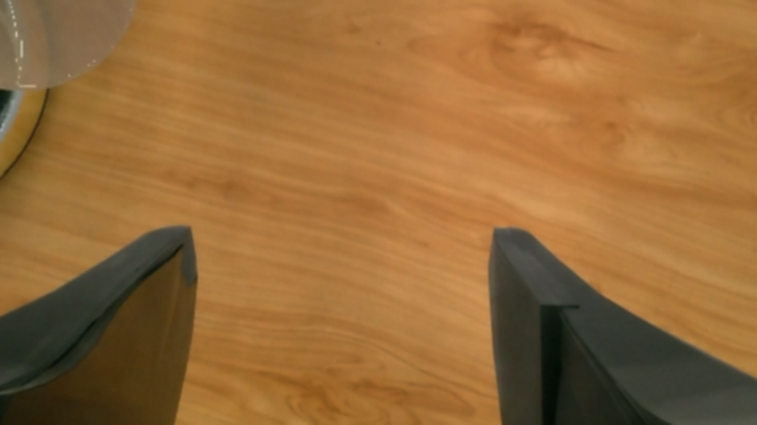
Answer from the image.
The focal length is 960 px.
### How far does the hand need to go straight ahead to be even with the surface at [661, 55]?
248 millimeters

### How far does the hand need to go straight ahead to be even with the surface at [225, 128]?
216 millimeters

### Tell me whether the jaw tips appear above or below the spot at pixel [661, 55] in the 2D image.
below

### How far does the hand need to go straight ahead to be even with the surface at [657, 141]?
212 millimeters

